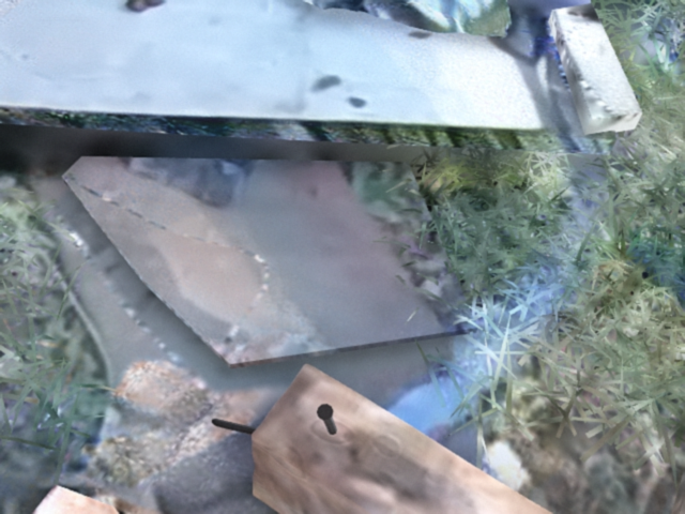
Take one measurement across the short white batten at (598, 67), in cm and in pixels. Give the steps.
Physical size ~ 2.7 cm
Endpoints: (566, 78), (618, 61)
Size in pixels = sqrt((618 - 566)**2 + (78 - 61)**2) = 55 px
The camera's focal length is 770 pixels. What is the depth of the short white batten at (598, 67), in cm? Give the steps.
Depth = focal length * physical size / size in pixels = 770 * 2.7 / 55 = 37.8 cm
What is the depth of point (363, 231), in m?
0.392
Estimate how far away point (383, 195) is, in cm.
40.4
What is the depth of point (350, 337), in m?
0.361
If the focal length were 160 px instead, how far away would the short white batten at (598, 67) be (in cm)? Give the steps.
Depth = focal length * physical size / size in pixels = 160 * 2.7 / 55 = 7.9 cm
